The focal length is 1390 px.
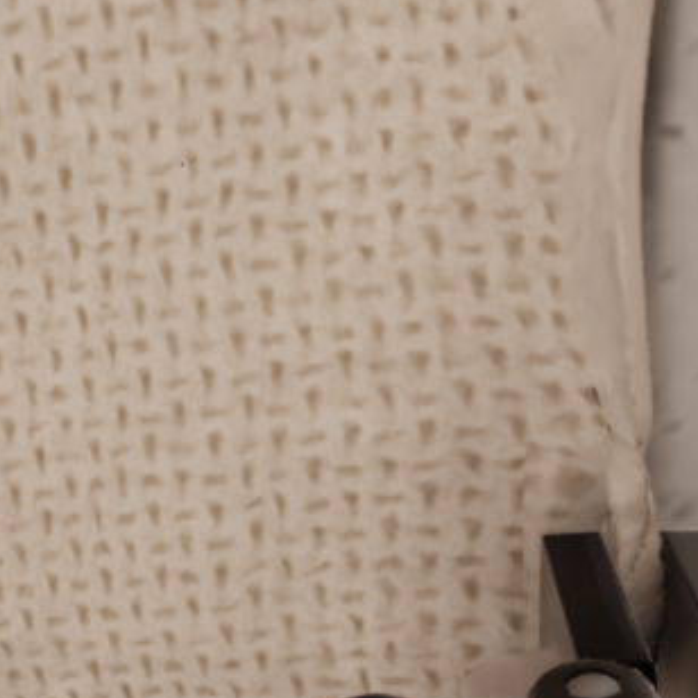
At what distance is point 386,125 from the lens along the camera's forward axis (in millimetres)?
160

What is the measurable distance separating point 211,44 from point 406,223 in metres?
0.029

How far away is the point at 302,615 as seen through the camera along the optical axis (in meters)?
0.177

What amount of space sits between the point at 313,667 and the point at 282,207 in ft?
0.197

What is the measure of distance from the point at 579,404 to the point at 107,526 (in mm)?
62

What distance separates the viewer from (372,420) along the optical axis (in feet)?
0.552

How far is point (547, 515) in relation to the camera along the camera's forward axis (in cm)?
16.8

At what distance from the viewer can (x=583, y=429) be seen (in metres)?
0.165

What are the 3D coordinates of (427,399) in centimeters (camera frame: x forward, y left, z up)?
(16.7, -0.9, -0.6)

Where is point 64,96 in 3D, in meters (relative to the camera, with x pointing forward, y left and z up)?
(0.165, 0.032, 0.029)

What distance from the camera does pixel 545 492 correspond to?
0.167m

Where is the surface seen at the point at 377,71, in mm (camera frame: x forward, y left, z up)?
(158, -3, 31)

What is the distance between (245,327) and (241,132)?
0.89 inches

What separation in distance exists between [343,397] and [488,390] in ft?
0.057

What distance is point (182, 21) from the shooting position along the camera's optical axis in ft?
0.524

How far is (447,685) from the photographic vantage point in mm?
178

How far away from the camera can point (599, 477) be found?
0.543 ft

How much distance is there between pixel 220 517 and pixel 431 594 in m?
0.028
